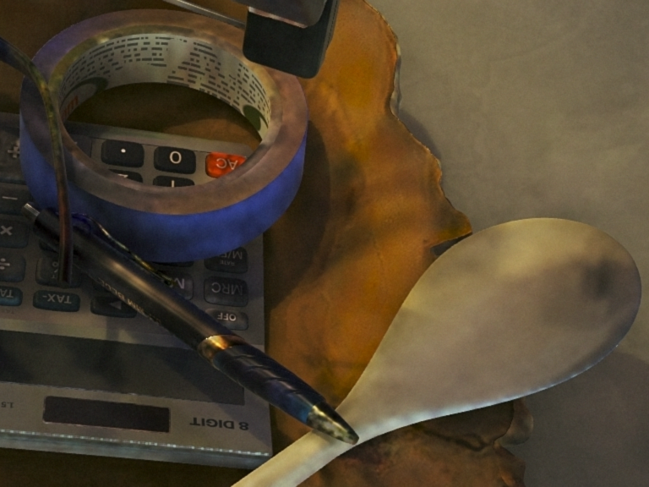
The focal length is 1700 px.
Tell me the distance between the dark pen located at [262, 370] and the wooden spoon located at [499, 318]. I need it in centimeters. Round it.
approximately 8cm
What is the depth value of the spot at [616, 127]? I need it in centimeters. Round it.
approximately 65cm
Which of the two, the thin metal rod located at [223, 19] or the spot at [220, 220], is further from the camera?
the spot at [220, 220]
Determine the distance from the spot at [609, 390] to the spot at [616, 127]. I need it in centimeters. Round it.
approximately 12cm
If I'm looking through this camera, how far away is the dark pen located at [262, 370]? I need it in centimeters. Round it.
approximately 49cm
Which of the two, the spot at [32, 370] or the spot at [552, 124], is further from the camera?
the spot at [552, 124]
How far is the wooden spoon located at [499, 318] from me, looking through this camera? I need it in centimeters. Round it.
approximately 53cm
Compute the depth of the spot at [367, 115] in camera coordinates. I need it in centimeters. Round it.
approximately 58cm
